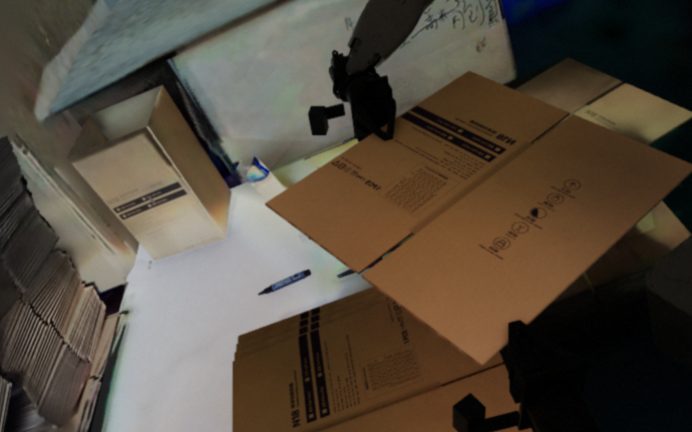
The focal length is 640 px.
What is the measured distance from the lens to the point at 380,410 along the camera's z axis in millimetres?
936

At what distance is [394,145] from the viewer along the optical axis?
39.04 inches

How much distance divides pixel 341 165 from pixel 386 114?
0.134 m

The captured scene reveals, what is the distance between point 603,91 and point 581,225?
718 mm

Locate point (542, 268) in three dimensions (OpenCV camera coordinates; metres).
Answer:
(0.238, 0.064, 0.780)

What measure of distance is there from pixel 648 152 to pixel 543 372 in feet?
1.443

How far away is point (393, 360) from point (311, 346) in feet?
0.530

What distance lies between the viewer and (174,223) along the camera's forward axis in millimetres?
1531

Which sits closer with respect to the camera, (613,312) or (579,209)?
(579,209)

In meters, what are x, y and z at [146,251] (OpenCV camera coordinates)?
(-0.494, 0.088, 1.596)

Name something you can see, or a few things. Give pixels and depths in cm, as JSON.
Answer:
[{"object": "upright beige carton", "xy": [163, 185], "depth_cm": 145.4}, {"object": "flat brown carton", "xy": [495, 225], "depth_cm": 84.3}]

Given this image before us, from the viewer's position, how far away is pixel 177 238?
5.132ft

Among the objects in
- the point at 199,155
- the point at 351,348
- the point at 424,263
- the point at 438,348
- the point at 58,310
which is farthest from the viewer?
the point at 199,155

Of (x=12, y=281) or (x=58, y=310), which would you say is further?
(x=58, y=310)

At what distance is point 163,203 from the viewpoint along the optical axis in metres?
1.491

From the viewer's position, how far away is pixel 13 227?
4.333 ft

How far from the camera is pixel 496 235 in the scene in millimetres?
829

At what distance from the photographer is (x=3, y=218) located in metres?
1.291
